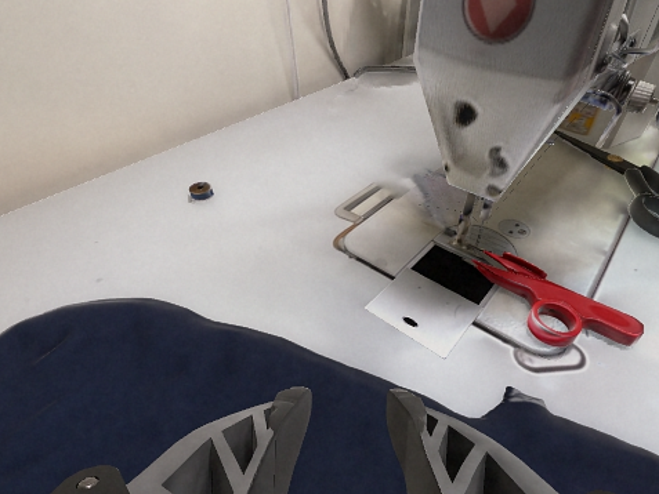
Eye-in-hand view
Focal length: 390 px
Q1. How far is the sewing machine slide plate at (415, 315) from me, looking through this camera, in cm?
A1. 25.8 centimetres

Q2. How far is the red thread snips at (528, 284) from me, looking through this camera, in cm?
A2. 26.0 centimetres

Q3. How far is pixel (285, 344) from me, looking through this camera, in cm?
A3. 23.4 centimetres

